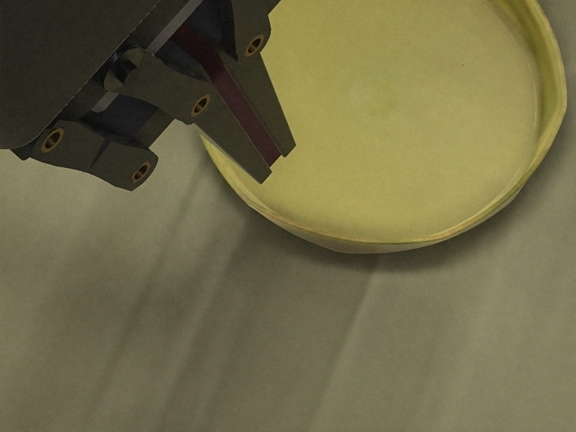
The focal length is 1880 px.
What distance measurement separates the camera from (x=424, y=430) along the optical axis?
508 millimetres

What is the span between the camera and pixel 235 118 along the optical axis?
446mm

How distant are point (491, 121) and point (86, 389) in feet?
0.464

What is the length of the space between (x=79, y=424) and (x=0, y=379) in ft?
0.085

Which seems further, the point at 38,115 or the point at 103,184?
the point at 103,184

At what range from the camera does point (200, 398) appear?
512 millimetres

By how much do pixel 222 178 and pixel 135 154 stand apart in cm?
14.3

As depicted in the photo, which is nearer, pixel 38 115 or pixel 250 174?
pixel 38 115

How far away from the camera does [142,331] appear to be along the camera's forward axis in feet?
1.709

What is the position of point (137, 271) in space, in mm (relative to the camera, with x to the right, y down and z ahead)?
(-42, 15, 529)

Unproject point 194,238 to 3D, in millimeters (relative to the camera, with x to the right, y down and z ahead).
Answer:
(-26, 6, 534)

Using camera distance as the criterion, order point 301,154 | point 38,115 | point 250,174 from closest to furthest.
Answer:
point 38,115 → point 250,174 → point 301,154

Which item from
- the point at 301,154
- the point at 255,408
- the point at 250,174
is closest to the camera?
the point at 250,174

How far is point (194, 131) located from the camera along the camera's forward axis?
1.804ft

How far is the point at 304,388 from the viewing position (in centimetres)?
51.4

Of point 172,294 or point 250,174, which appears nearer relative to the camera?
point 250,174

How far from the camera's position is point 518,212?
53.9 centimetres

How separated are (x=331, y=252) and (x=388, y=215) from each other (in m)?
0.019

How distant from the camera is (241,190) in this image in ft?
1.716

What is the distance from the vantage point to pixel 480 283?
52.8cm

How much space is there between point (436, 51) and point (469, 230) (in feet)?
0.193

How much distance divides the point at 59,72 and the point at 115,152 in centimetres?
5.4

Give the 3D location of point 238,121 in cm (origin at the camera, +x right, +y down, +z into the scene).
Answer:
(-1.2, -2.3, 45.1)
